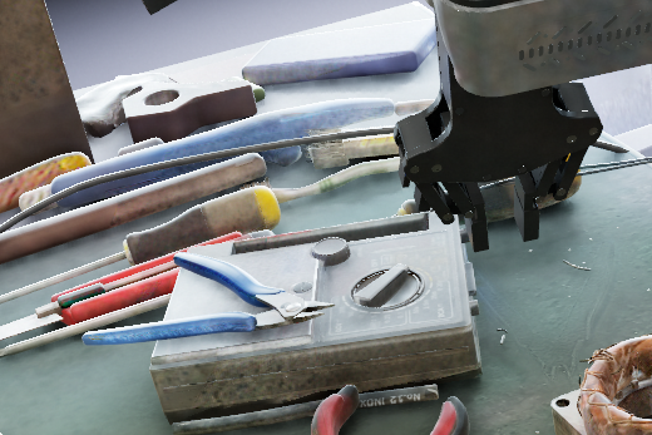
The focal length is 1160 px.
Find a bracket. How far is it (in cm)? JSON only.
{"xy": [196, 108], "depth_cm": 93.8}
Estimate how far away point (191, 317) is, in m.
0.566
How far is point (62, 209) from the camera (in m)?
0.849
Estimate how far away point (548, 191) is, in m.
0.539
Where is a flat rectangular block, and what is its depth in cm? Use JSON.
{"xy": [336, 47], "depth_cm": 101.0}
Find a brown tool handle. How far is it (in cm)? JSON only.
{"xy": [87, 223], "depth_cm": 78.9}
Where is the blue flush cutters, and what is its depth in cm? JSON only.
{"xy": [253, 291], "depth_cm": 58.1}
